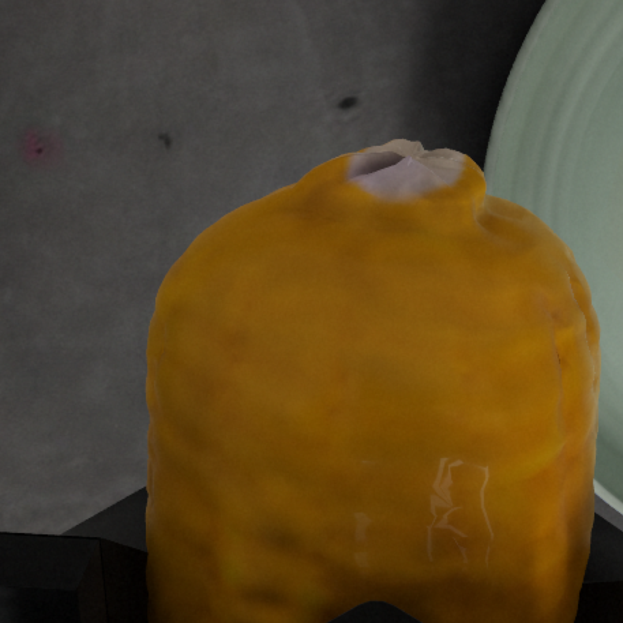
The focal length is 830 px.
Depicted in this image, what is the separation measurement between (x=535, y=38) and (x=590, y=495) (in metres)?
0.16

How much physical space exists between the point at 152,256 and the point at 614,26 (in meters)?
0.14

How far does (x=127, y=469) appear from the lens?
0.26m

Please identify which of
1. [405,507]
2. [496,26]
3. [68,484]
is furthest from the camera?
[68,484]

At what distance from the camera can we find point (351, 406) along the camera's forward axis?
0.179 ft

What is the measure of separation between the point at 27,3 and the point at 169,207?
66 mm

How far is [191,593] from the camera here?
61mm

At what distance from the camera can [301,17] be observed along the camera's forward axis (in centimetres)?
22.7

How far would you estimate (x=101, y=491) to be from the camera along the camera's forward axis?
0.854 feet

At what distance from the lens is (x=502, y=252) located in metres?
0.06

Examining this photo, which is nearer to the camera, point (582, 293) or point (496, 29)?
point (582, 293)

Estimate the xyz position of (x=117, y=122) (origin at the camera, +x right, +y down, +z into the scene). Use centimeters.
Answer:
(-5.4, -5.3, 23.7)

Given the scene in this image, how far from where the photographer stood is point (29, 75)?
0.24m

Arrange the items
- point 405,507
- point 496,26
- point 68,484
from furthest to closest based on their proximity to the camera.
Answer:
point 68,484 > point 496,26 > point 405,507

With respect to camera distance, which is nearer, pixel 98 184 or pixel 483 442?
pixel 483 442

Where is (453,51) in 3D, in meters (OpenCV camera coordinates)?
(0.038, -0.070, 0.226)

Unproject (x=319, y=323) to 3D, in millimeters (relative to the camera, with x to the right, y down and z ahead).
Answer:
(1, 1, 56)

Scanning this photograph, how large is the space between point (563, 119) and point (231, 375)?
18.6cm

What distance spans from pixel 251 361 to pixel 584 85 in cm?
18.9

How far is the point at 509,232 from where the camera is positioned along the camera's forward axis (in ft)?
0.21

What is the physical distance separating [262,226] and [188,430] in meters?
0.02

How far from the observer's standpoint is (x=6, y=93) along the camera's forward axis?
238 mm

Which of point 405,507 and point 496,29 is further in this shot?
point 496,29
